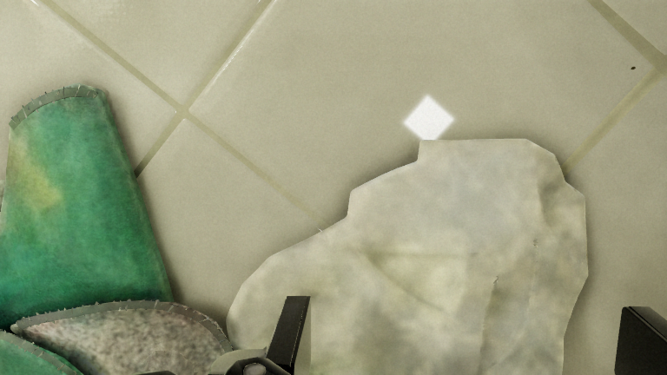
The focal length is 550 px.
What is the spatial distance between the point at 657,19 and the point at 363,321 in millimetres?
135

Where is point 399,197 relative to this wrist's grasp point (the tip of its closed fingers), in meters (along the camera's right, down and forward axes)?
(-0.016, -0.035, 0.009)

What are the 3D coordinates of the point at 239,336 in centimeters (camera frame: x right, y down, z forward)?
(-3.4, 5.3, 19.5)

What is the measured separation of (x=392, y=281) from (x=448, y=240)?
23mm

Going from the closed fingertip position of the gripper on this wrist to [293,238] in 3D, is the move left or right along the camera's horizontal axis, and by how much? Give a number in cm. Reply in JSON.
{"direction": "left", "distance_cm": 5.1}

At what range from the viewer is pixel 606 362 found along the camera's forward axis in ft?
0.643

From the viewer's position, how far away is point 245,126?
18.3cm

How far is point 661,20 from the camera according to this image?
0.172m

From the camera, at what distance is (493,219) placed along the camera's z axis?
172 mm

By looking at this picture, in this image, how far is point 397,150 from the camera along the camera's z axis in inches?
7.21

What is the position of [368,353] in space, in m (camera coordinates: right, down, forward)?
(0.012, 0.056, 0.184)

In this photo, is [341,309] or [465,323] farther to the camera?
[341,309]

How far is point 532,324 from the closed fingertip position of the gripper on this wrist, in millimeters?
25

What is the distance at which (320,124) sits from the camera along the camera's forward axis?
182mm

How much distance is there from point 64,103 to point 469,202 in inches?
5.15

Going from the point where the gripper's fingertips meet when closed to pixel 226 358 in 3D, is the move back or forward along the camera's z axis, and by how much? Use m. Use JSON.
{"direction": "back", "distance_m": 0.043}

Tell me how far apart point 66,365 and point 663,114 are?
205 millimetres

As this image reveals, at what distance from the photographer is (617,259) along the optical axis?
188 mm

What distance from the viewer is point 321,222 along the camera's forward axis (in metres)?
0.190

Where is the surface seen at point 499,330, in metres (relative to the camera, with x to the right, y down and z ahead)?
(0.051, 0.044, 0.168)

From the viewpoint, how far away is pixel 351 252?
0.183 metres

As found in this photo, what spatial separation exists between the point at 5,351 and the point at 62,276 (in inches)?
1.06
